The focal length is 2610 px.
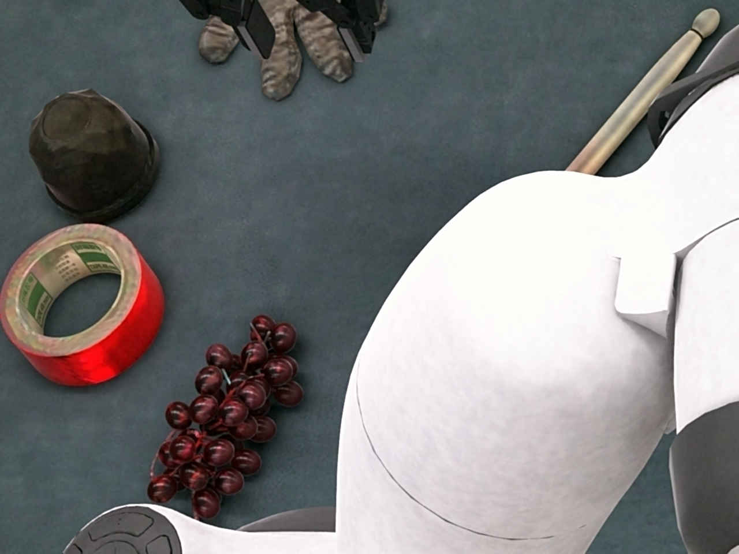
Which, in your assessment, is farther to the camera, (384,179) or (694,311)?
(384,179)

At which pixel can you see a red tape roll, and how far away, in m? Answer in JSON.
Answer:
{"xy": [32, 287], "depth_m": 1.785}

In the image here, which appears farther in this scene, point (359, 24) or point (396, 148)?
point (396, 148)

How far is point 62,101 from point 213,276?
0.539ft

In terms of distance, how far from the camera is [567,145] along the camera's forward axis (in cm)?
174.3

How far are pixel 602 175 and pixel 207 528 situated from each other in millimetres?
640

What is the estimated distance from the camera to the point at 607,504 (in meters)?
0.925

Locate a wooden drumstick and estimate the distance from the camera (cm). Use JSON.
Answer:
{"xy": [590, 165], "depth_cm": 171.2}

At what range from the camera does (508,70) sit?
1791mm

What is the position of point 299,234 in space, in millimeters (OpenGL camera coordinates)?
(-47, 29, -1774)

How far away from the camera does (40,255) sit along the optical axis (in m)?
1.780

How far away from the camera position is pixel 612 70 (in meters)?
1.763

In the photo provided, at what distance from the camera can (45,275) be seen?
1.792 m

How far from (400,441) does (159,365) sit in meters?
0.861

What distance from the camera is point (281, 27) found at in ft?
6.097

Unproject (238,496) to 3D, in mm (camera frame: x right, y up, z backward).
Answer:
(-85, -141, -1681)

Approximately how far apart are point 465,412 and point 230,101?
39.64 inches

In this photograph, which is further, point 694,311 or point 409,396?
point 409,396

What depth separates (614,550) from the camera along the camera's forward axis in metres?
1.577
